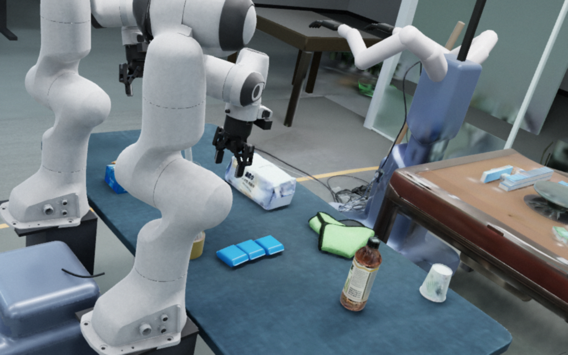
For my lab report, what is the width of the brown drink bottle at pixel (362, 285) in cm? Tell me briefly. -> About 6 cm.
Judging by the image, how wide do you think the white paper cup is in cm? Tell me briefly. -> Something like 6 cm.
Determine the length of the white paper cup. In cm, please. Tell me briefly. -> Roughly 10 cm at its longest.
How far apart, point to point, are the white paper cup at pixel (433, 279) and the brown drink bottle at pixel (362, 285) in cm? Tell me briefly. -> Roughly 25 cm in a straight line.
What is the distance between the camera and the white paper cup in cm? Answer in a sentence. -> I'd say 151 cm.
